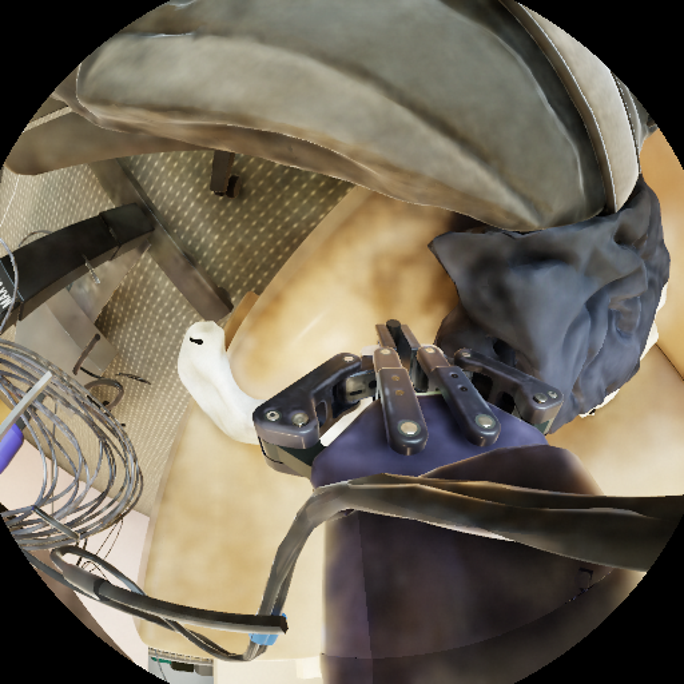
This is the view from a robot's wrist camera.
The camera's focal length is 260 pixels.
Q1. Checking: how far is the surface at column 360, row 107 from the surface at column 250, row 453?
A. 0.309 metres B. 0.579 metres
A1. A.

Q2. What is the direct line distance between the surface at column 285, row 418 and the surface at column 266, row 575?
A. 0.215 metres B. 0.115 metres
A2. A.

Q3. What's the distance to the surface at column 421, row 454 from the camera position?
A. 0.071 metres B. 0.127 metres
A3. A.

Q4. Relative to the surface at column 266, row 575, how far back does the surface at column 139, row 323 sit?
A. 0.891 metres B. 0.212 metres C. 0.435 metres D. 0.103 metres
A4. C.

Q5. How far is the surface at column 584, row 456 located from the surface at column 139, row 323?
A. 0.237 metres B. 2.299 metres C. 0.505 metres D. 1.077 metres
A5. D.

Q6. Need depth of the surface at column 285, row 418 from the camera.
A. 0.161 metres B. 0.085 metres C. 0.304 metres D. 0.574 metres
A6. B.

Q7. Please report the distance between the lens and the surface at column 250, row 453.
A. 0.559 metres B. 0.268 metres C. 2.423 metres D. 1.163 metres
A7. B.

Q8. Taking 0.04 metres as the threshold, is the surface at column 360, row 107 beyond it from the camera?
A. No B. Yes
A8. B.

